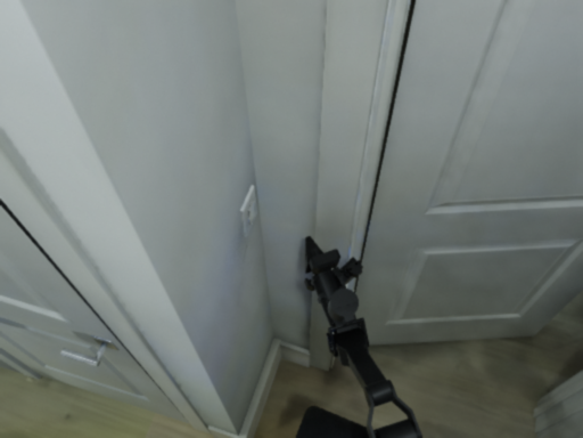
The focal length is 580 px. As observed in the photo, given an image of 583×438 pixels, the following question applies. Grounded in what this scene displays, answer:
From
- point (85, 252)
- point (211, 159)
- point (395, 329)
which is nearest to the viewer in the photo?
point (85, 252)

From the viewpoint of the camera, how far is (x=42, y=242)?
855 mm

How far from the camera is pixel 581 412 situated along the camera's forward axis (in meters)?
1.781

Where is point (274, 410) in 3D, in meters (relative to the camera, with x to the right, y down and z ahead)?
(-0.062, 0.714, 2.181)

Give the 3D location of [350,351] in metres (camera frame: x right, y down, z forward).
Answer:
(0.117, 0.265, 1.164)

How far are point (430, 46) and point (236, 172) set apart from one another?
1.355 feet

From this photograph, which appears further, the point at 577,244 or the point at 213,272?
the point at 577,244

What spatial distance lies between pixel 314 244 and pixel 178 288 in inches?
16.37

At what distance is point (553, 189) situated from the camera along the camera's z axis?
53.36 inches

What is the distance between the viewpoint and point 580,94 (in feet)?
3.505

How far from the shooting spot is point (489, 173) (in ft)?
4.207

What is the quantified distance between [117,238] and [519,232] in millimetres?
1117

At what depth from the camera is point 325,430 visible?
1.368 meters

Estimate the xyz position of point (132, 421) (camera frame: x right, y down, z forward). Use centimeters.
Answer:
(-59.1, 75.2, 216.8)

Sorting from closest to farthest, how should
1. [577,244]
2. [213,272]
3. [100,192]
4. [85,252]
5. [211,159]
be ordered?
[100,192]
[85,252]
[211,159]
[213,272]
[577,244]

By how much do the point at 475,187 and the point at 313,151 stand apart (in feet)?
1.450

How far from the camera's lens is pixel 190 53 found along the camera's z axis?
2.469ft

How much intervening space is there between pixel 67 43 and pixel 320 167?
2.190 ft

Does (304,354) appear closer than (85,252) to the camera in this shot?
No

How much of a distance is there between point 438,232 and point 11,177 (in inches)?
42.73

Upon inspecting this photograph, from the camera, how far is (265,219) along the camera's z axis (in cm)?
139.9

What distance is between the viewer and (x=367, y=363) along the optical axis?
1117 mm

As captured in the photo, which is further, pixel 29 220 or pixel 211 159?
pixel 211 159
